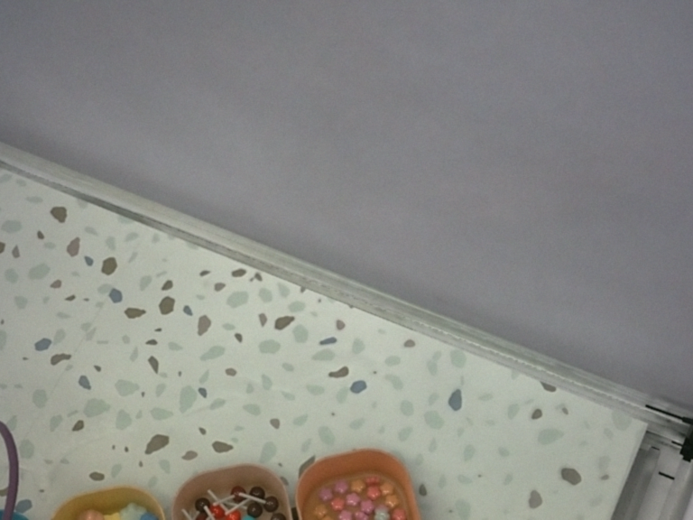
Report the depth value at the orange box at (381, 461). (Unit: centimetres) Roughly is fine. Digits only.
146

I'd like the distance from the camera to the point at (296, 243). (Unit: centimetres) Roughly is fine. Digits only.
158

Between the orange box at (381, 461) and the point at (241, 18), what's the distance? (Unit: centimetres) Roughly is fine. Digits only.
41

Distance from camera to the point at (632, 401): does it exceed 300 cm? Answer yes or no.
no

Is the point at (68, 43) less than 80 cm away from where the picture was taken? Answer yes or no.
no

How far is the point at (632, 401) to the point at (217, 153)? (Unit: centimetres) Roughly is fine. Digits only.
44

